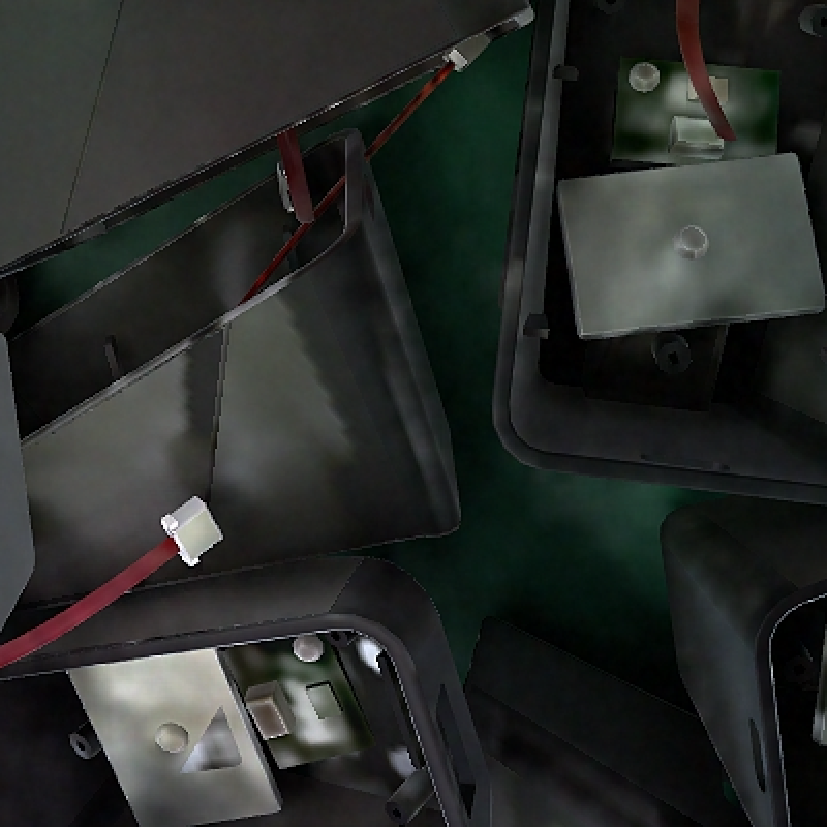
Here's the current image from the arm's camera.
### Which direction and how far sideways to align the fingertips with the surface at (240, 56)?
2.0 centimeters to the left

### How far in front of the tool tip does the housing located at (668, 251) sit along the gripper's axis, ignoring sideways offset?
6.8 centimeters

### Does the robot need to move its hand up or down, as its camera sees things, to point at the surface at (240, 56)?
up

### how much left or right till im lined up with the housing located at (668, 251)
2.5 centimeters to the right

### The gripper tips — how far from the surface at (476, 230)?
8.7 centimeters

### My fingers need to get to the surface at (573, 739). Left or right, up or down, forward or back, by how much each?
1.7 centimeters to the right, 6.4 centimeters down, 5.7 centimeters forward

